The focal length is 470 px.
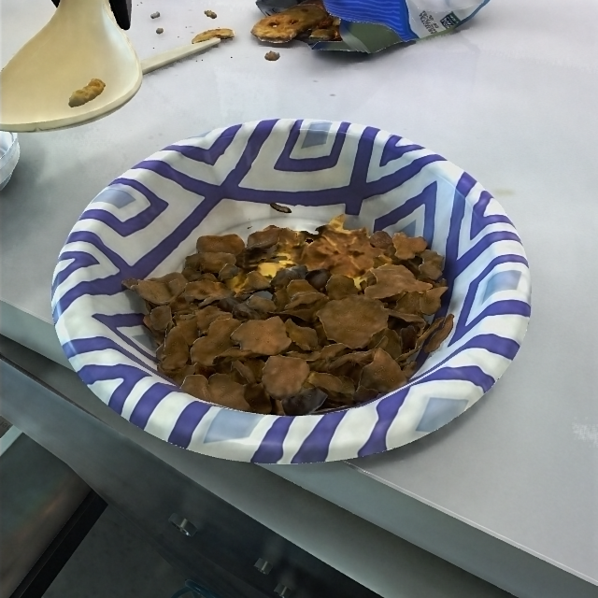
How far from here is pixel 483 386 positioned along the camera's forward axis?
0.12m

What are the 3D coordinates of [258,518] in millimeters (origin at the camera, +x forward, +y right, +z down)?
(178, -15, 83)

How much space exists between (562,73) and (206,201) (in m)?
0.27

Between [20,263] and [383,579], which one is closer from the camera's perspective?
[383,579]

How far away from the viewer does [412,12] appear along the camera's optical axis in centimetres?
34.9

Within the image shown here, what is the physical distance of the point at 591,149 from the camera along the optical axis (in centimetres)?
25.3

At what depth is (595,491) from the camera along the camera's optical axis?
13.8 cm

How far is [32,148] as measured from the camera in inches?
10.28

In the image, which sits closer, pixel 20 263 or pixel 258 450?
pixel 258 450

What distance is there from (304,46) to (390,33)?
0.207 ft

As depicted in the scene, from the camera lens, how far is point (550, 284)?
0.625 feet

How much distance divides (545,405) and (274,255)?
0.11 meters

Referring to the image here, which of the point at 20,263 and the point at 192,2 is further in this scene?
the point at 192,2

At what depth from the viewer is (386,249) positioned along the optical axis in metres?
0.19

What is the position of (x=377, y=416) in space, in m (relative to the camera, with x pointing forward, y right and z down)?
(0.111, 0.019, 0.028)

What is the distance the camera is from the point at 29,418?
0.27 meters

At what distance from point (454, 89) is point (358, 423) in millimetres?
264
